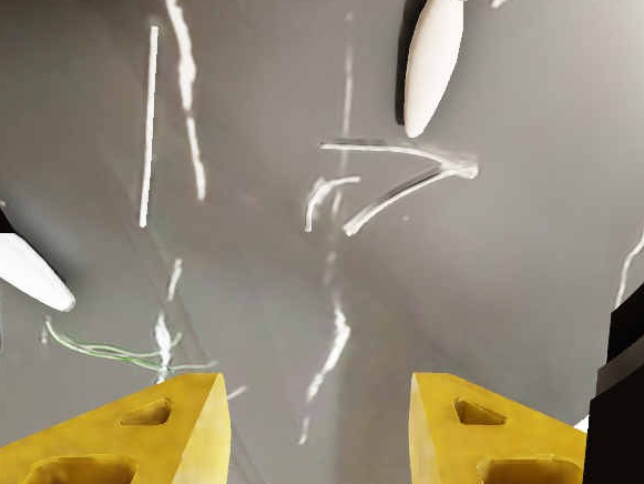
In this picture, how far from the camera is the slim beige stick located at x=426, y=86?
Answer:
18.9 centimeters
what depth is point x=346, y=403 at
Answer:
26.1 centimeters
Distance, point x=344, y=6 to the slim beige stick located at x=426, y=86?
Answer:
2.5 centimeters
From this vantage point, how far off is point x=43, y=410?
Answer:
27.4 centimeters
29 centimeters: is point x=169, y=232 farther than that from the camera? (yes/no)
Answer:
No
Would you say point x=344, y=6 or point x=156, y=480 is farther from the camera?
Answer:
Point x=344, y=6
